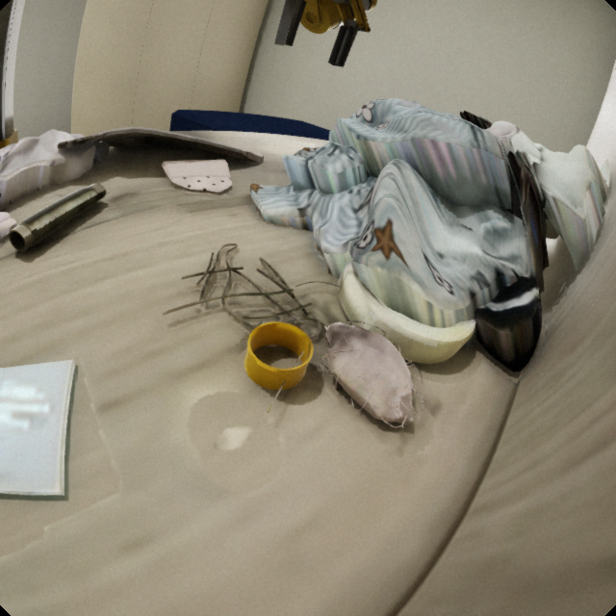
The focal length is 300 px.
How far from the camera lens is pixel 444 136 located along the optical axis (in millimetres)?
125

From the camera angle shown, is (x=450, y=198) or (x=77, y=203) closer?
(x=77, y=203)

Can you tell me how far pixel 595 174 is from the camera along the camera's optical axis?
103mm

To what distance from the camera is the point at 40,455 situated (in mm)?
42

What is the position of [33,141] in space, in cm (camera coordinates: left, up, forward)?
(19.7, 11.9, 12.0)

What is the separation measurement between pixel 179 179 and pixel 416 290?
0.533 feet

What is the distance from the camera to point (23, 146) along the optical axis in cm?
11.4

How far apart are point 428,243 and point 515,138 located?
0.124 m

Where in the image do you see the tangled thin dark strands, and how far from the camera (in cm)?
(294,296), 10.6 cm

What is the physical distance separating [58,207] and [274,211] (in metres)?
0.116

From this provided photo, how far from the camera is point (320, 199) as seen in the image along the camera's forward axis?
6.13 inches

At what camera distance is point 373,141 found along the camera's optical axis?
0.146 m

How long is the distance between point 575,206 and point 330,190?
13.8cm

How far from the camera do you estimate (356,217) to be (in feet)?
0.451

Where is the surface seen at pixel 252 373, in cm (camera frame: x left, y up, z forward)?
(1.5, -1.8, 7.9)

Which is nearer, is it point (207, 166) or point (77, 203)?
point (77, 203)

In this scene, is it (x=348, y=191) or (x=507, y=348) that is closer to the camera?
(x=507, y=348)

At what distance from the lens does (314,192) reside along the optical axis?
0.162 m

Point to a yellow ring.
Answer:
(257, 369)
